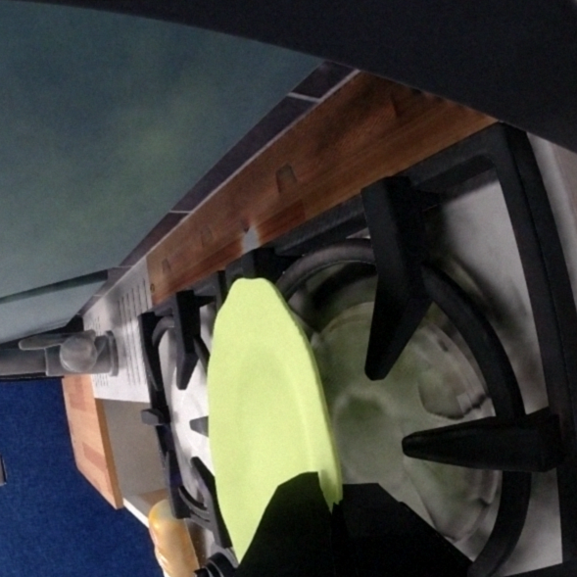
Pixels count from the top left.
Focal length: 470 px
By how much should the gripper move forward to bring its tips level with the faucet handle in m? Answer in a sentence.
To be level with the faucet handle, the gripper must still advance 0.320 m.
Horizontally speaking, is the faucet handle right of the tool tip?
nope
